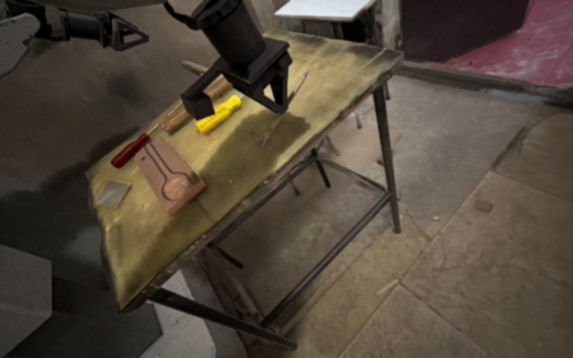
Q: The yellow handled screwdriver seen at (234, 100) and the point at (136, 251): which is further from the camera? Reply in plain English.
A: The yellow handled screwdriver seen at (234, 100) is more distant.
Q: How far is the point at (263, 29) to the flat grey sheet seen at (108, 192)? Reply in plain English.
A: 100.0 centimeters or so.
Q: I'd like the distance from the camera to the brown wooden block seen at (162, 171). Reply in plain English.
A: Looks like 47.2 centimeters.
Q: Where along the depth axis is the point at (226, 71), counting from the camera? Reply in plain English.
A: About 33.0 centimeters.
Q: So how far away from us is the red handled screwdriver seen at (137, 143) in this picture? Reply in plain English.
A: 56.6 centimeters, roughly.
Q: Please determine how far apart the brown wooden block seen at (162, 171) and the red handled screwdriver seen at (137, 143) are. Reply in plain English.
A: Around 15.1 centimeters.
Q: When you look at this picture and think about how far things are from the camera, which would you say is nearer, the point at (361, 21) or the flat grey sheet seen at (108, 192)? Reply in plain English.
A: I'd say the flat grey sheet seen at (108, 192).
